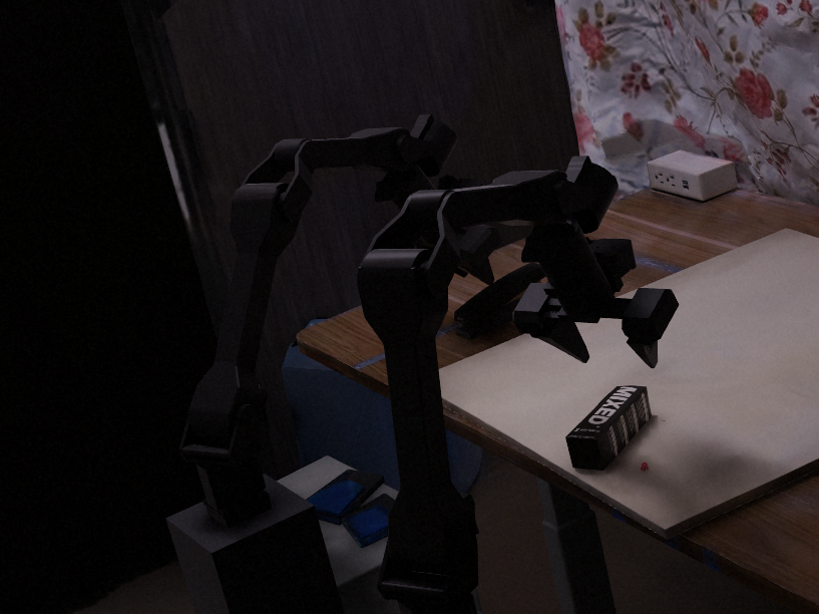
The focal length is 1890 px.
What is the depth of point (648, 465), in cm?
212.3
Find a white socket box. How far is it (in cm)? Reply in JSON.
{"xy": [715, 178], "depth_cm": 293.0}
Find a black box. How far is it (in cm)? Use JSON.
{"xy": [628, 403], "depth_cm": 218.5}
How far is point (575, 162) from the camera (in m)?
2.04
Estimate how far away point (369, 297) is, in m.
1.78
